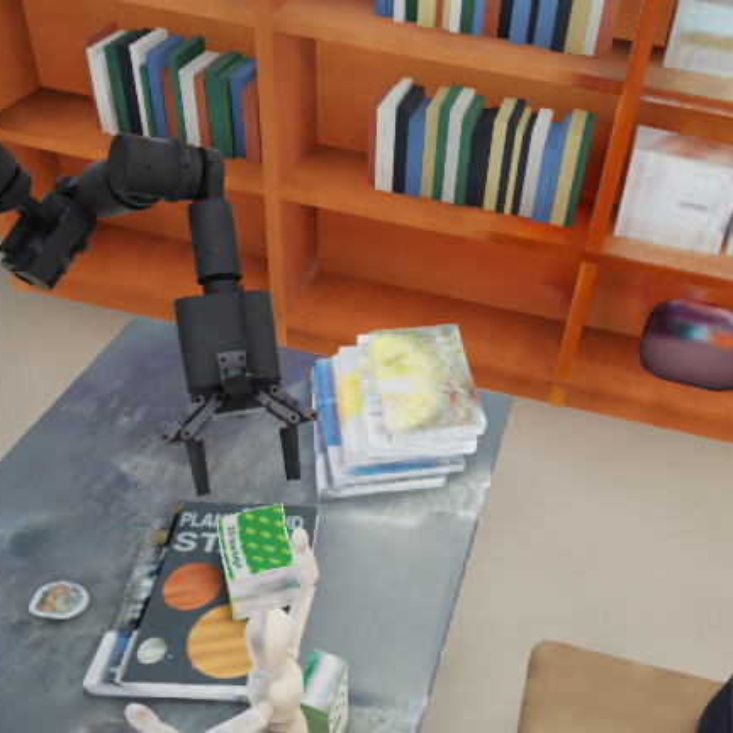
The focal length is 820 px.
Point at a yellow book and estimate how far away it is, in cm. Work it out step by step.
Pixel: (418, 374)
Edge pixels: (378, 391), (469, 374)
Size in the image = sqrt((469 - 378)**2 + (391 - 374)**2) = 93 px
Real size ~ 12.7 cm
Distance = focal length * real size / size in the image = 820 * 12.7 / 93 = 112.0 cm
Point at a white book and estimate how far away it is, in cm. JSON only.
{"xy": [370, 416], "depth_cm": 106.4}
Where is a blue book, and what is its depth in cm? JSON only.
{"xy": [452, 462], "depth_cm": 109.2}
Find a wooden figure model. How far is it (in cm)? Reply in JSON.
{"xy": [275, 679], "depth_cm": 58.9}
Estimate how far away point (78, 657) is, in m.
0.868
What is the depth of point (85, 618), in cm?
90.2
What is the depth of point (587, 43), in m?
1.791
